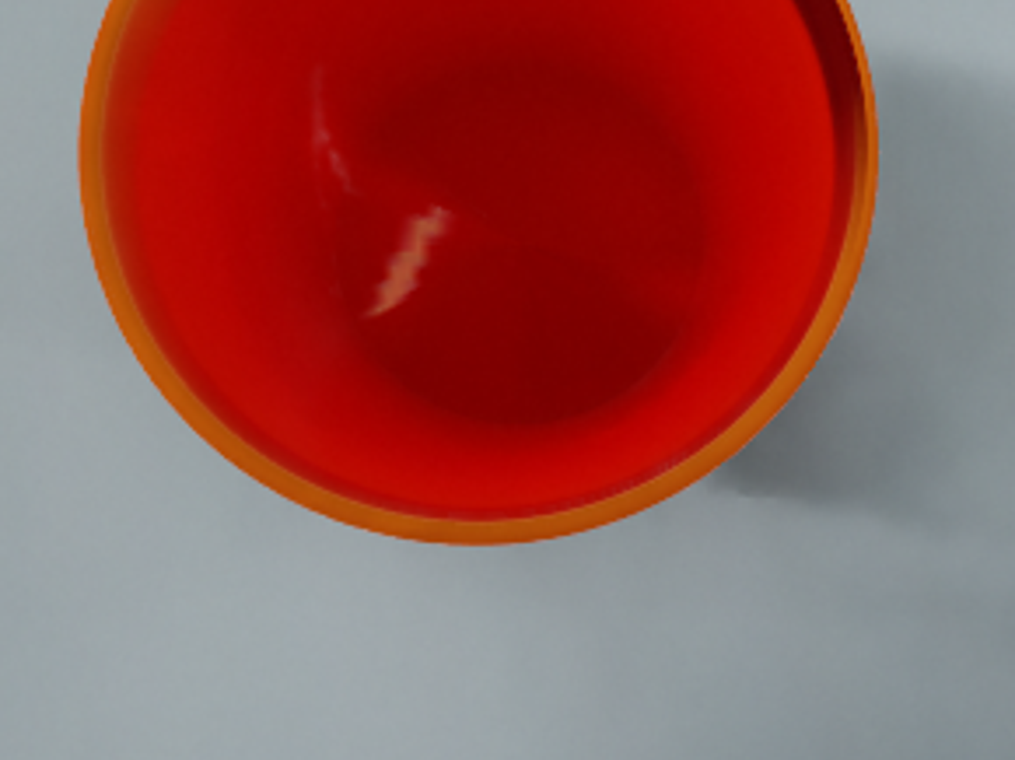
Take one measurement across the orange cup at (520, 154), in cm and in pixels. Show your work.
Real size ≈ 6.9 cm
Edges: (77, 154), (877, 154)
Size in pixels = 877 - 77 = 800 px
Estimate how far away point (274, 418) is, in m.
0.120
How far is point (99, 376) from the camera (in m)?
0.183
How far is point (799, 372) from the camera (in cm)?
10.9
